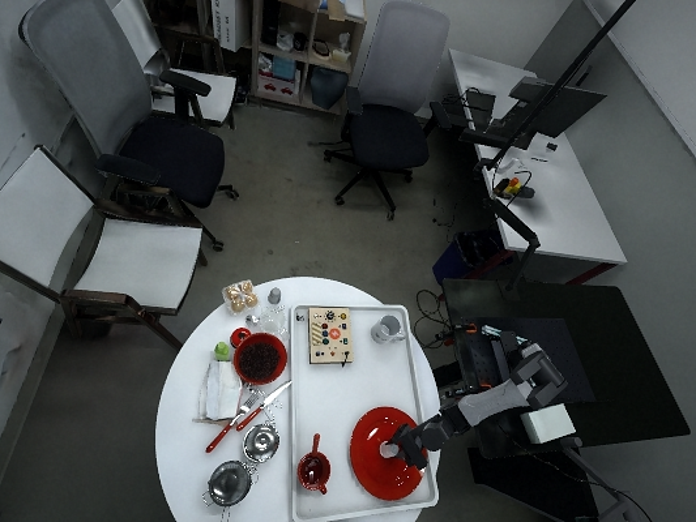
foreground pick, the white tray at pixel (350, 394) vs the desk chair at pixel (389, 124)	The white tray
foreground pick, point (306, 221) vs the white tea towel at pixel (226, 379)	The white tea towel at pixel (226, 379)
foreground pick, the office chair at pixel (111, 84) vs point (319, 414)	Point (319, 414)
